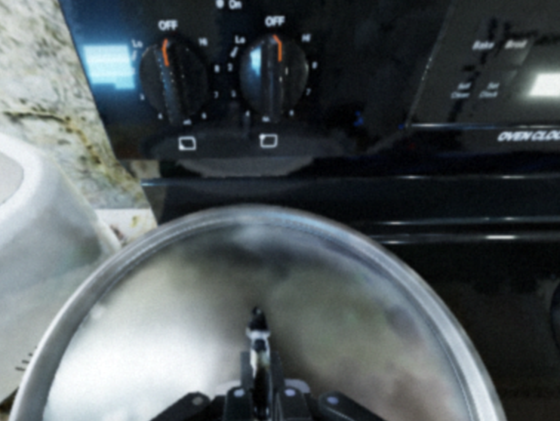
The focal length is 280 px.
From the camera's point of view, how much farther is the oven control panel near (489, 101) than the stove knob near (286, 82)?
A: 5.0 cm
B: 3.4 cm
A: 5.0 cm

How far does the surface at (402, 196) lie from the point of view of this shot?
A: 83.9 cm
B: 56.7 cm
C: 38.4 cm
C: 38.4 cm

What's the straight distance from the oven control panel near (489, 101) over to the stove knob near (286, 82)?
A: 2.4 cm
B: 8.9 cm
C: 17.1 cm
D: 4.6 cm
C: 17.1 cm

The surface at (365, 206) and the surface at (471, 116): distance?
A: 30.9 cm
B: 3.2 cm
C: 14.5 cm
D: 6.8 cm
C: 14.5 cm

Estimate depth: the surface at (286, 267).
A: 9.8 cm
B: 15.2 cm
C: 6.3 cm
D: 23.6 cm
D: 23.6 cm

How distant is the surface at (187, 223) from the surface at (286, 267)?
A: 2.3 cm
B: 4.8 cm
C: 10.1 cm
C: 10.1 cm

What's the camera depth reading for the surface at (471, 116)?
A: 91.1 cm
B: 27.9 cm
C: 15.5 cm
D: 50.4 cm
B: 27.9 cm

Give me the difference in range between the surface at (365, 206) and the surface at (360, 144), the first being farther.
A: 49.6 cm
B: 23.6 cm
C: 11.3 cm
C: 11.3 cm

